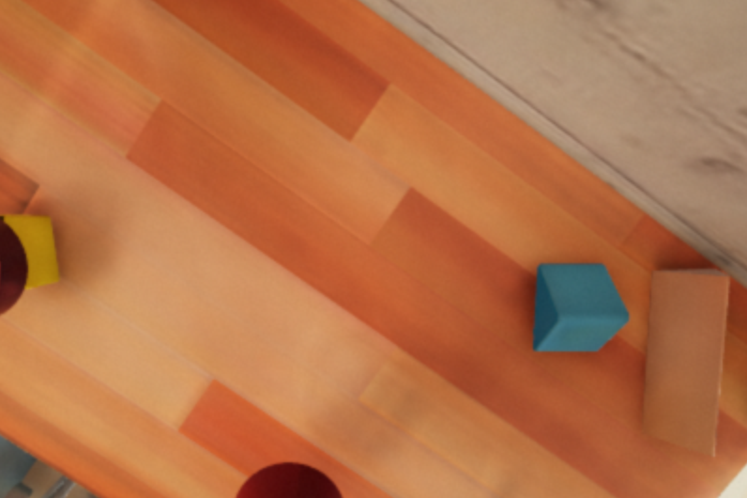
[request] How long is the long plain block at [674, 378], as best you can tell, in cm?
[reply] 7.6
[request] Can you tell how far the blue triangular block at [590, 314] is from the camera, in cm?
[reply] 17.6
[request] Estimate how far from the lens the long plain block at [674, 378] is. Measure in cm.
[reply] 18.8
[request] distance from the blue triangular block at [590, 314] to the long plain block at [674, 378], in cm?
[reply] 5.4
